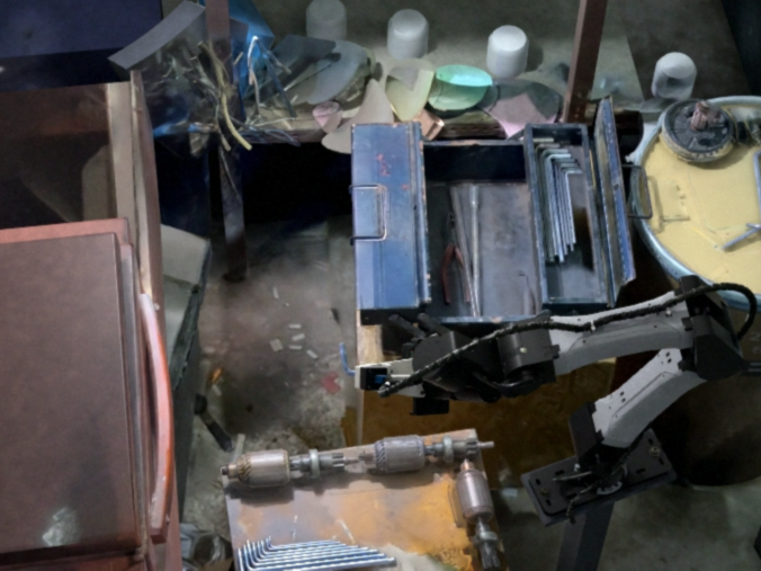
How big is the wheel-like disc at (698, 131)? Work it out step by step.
Physical span: about 12.7 cm
Opposite edges: (657, 131), (735, 131)
Apparent span = 735 - 657 = 78 px
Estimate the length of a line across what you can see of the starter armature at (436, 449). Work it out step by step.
Physical span: about 20.7 cm
Opposite edges: (359, 457), (494, 444)
Apparent span = sqrt((494 - 359)^2 + (457 - 444)^2) = 136 px
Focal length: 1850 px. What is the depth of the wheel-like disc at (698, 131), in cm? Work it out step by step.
Depth = focal length * physical span / apparent span = 1850 * 12.7 / 78 = 301.2 cm
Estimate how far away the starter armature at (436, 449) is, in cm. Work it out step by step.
Depth = focal length * physical span / apparent span = 1850 * 20.7 / 136 = 281.6 cm
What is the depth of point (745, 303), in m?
2.823
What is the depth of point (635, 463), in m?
2.668
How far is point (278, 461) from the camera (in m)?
2.757
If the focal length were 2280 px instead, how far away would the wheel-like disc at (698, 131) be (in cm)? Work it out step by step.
Depth = focal length * physical span / apparent span = 2280 * 12.7 / 78 = 371.2 cm
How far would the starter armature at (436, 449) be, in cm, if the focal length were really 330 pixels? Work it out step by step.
Depth = focal length * physical span / apparent span = 330 * 20.7 / 136 = 50.2 cm
